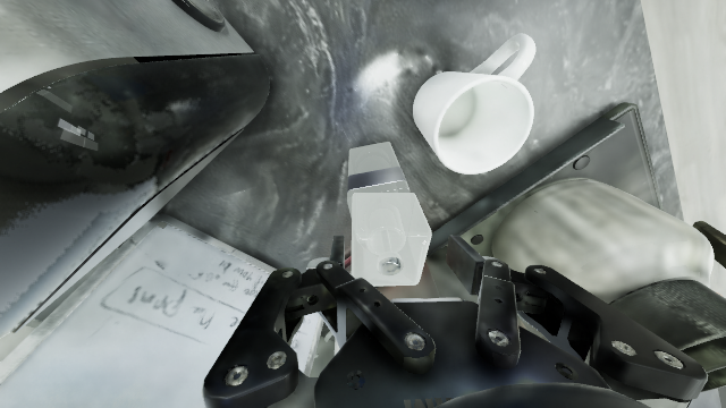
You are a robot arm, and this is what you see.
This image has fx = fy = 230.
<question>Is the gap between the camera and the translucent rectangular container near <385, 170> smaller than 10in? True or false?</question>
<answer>true</answer>
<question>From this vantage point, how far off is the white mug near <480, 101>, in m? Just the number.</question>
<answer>0.221</answer>
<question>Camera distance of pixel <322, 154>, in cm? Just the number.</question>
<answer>25.9</answer>
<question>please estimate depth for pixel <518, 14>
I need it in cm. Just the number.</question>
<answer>19.9</answer>
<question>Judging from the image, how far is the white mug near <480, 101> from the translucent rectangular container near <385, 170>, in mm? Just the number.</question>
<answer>119</answer>
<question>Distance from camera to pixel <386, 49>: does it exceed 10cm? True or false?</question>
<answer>true</answer>
